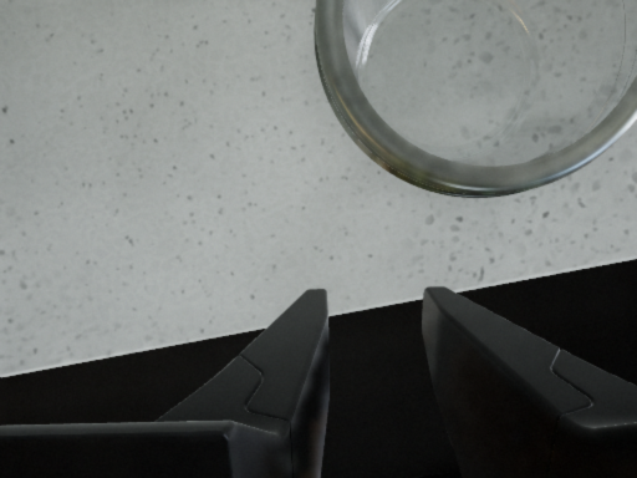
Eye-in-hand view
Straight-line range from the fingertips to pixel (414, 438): 32.6 centimetres.
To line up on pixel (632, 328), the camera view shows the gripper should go down.
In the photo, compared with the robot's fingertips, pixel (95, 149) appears higher.
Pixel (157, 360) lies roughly 33.9 centimetres from the fingertips.
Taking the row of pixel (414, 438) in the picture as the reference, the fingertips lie above it.
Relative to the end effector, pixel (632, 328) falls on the right.
